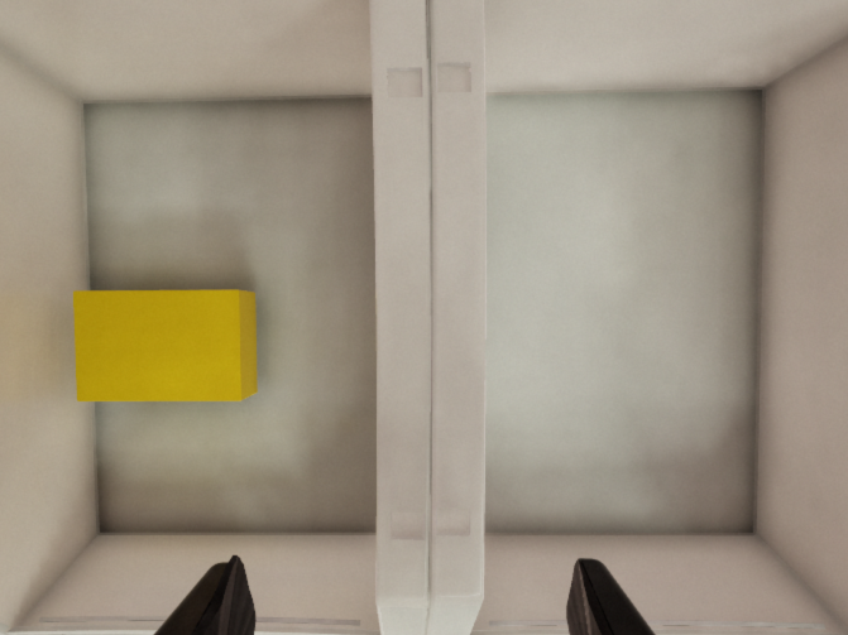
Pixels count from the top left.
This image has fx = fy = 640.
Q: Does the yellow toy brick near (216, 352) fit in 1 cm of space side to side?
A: no
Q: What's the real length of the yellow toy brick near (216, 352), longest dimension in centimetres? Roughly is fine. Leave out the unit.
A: 5
